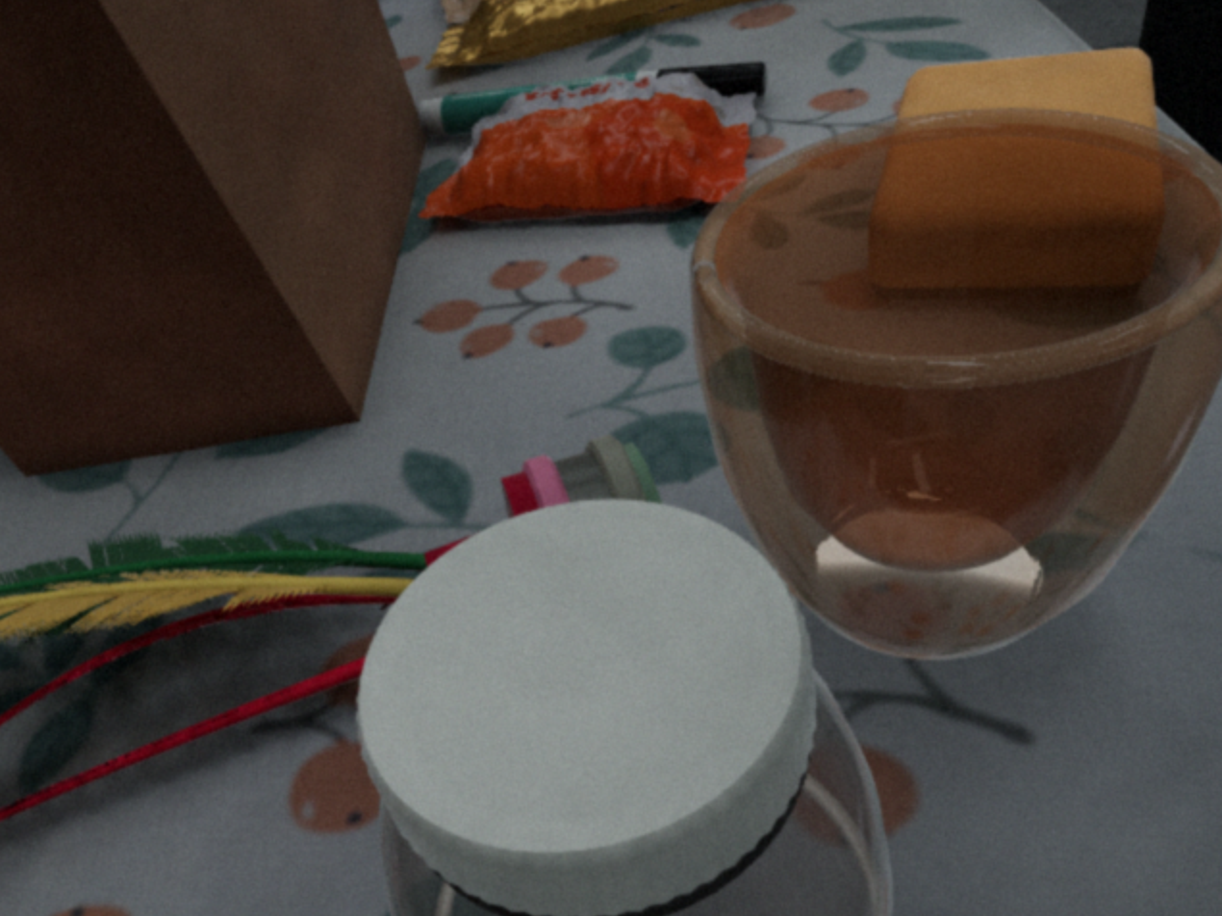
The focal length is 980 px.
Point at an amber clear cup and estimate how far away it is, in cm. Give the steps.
Location: (1072, 306)
Edges: (965, 109), (994, 650)
Span in the image = sqrt((994 - 965)^2 + (650 - 109)^2) = 542 px
Actual span ≈ 9.5 cm
Distance from the camera = focal length * actual span / span in the image = 980 * 9.5 / 542 = 17.2 cm
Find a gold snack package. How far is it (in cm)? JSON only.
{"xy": [564, 8], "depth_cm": 47.1}
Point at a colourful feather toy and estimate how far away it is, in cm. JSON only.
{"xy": [303, 591], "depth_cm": 19.4}
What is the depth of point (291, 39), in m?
0.305
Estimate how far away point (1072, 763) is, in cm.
16.8
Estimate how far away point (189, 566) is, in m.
0.219
